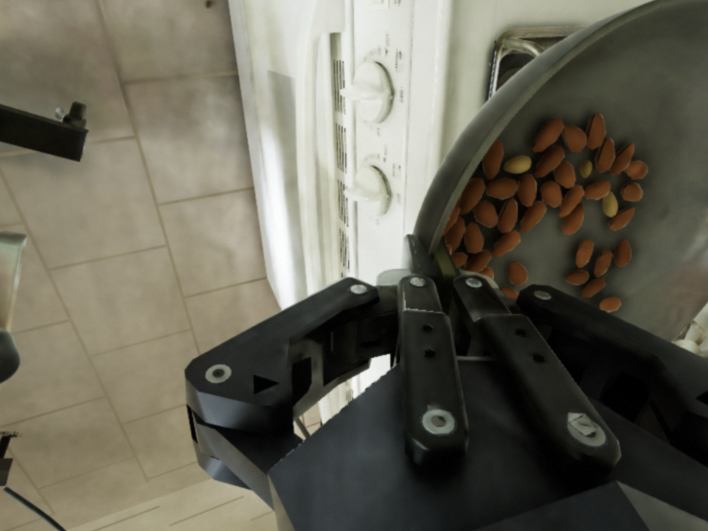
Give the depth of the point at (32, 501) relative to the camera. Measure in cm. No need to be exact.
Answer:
The camera is 143 centimeters from the point at (32, 501).
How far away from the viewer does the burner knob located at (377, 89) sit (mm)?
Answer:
351 millimeters or so.
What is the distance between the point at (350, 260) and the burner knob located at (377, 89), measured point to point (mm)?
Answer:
Looks like 217 millimeters.
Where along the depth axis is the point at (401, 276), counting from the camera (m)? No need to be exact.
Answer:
0.14 meters or so.
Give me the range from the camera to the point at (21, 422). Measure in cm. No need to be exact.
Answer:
Close to 128 centimeters.
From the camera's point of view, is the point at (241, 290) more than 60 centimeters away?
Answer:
yes
